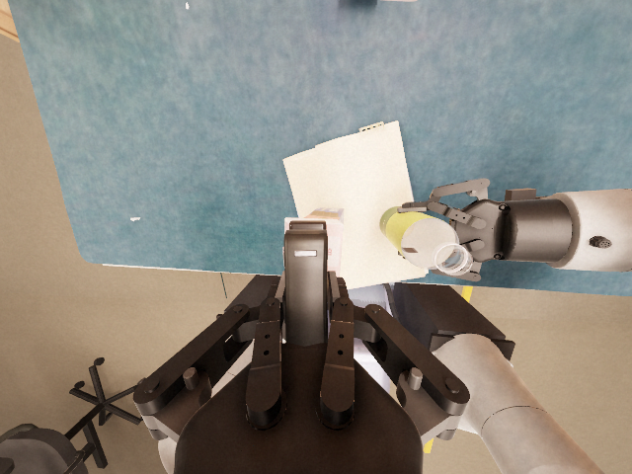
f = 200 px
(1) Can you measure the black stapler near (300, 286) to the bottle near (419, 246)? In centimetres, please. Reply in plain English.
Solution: Somewhere around 15.6 cm.
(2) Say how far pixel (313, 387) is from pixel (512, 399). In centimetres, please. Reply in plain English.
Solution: Best guess: 44.5 cm.
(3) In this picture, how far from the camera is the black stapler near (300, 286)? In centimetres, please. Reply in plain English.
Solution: Its depth is about 12.4 cm.
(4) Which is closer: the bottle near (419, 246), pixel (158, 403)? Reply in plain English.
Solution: It's pixel (158, 403).
